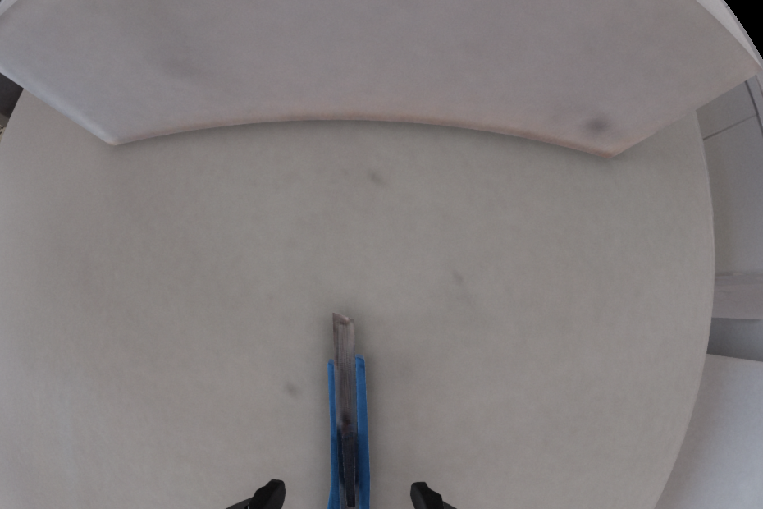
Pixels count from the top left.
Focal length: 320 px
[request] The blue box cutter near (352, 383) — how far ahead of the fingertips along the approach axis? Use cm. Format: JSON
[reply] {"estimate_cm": 4.0}
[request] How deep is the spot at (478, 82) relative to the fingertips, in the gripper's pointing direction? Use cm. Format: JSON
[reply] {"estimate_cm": 3.6}
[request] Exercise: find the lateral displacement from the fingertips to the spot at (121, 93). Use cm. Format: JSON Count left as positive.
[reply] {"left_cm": 11.0}
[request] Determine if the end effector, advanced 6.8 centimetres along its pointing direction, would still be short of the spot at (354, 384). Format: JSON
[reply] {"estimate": false}
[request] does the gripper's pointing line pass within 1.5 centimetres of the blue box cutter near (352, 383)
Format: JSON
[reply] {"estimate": false}
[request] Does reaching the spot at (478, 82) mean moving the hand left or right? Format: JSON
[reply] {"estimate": "right"}
